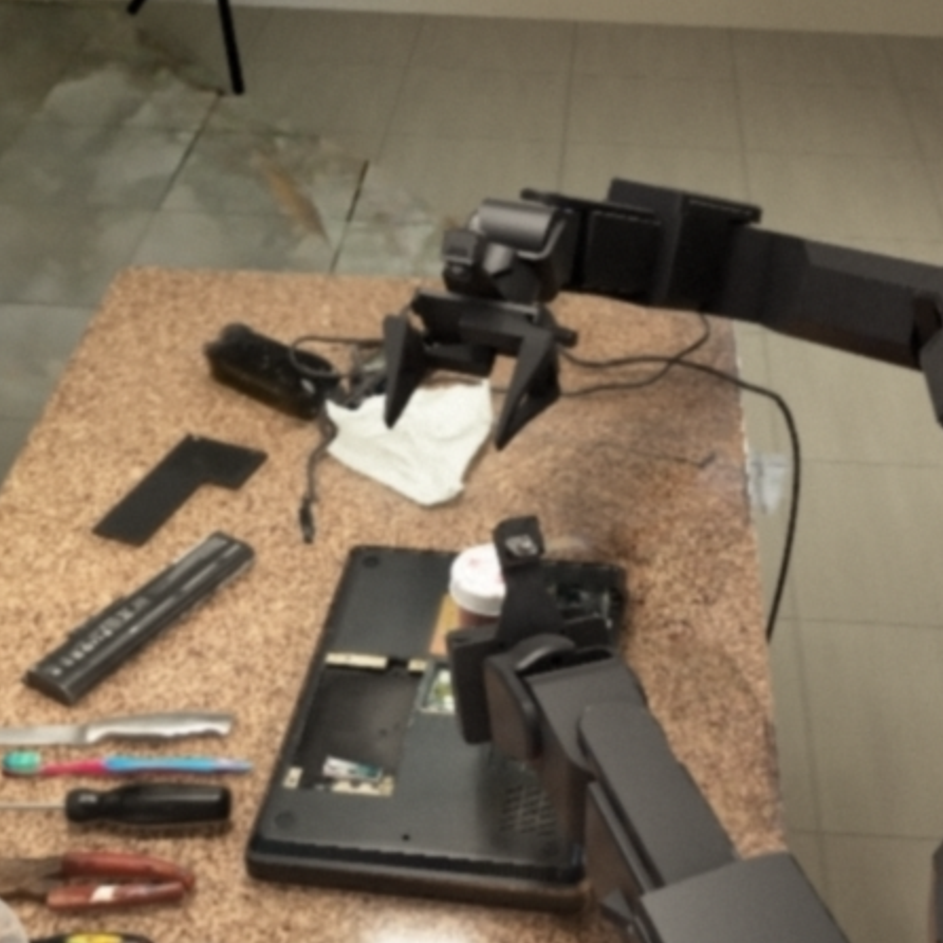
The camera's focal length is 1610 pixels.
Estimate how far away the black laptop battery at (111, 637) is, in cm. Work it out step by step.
Real size ≈ 21.1 cm
Edge pixels: (40, 693), (238, 539)
Size in the image = √((238 − 40)² + (693 − 539)²) = 251 px
Depth = focal length × real size / size in the image = 1610 × 21.1 / 251 = 135.3 cm
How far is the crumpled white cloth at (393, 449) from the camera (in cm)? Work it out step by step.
Real size ≈ 13.8 cm
Edge pixels: (336, 458), (485, 437)
Size in the image = √((485 − 336)² + (458 − 437)²) = 150 px
Depth = focal length × real size / size in the image = 1610 × 13.8 / 150 = 148.1 cm
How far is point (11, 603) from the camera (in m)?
1.31
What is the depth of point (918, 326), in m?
1.26
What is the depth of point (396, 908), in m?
1.07
